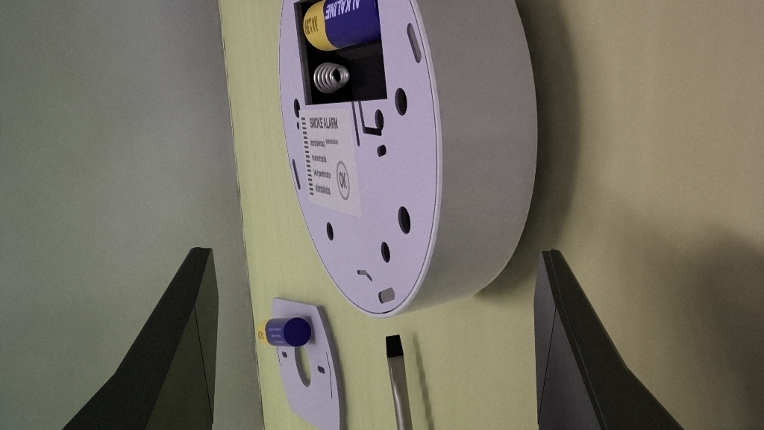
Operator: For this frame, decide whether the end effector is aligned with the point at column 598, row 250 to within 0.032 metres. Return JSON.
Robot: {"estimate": false}
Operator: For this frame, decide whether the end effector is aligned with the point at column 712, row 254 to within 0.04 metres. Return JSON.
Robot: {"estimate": false}
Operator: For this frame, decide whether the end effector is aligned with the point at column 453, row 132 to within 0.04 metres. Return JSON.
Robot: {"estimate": true}
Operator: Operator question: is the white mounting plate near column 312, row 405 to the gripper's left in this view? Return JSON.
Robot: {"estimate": true}
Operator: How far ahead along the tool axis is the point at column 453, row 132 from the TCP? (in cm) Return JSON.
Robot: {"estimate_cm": 3.8}
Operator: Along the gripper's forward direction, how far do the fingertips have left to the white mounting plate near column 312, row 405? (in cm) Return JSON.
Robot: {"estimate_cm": 16.2}
